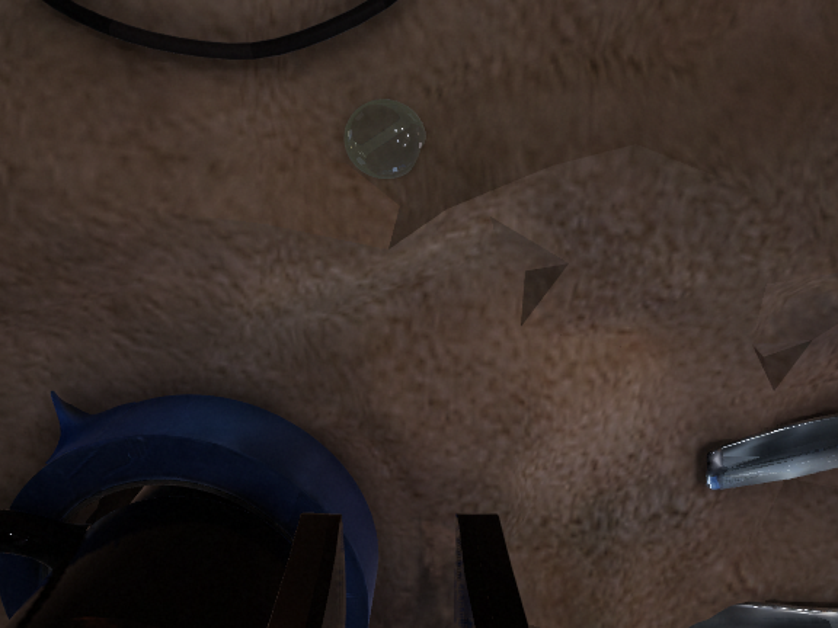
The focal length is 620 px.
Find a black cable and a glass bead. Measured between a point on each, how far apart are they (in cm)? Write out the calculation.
Black cable: at (76, 12), depth ≈ 13.4 cm
Glass bead: at (380, 134), depth ≈ 14.7 cm
Difference in the image plane ≈ 7.0 cm
Depth difference = 14.7 - 13.4 = 1.3 cm
Straight-line distance = √(difference in the image plane² + depth difference²) = √(7.0² + 1.3²) = 7.1 cm
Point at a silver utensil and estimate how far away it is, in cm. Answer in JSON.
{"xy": [790, 461], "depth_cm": 17.9}
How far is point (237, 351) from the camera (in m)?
0.18
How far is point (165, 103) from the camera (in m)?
0.15
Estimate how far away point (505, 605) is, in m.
0.08
